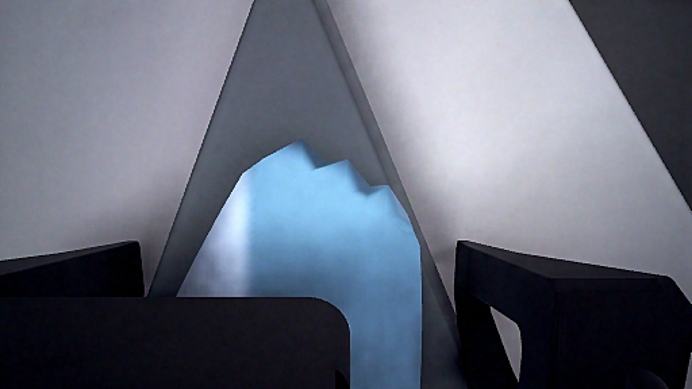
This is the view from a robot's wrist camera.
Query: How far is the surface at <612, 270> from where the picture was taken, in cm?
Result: 12.6 centimeters.
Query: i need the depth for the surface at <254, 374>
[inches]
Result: 3.8 inches.
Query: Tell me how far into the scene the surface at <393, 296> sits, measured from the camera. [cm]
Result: 16.0 centimeters.
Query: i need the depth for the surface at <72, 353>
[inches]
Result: 4.1 inches.
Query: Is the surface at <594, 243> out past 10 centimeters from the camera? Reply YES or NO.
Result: YES.
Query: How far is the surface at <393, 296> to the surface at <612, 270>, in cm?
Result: 4.7 centimeters.
